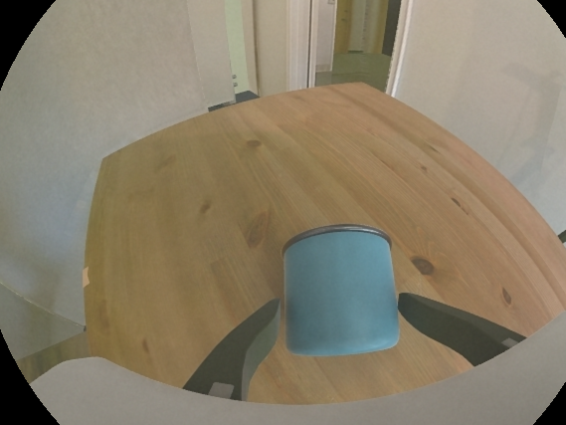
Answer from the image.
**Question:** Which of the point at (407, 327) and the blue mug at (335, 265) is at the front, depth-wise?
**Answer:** the blue mug at (335, 265)

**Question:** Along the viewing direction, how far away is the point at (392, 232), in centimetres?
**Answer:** around 23.2cm

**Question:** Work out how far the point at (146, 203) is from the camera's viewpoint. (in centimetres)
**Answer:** around 28.0cm

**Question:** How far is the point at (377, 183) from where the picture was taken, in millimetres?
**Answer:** around 282mm

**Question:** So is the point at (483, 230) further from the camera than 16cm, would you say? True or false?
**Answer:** true

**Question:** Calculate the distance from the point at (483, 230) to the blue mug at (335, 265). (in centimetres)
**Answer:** around 27.2cm

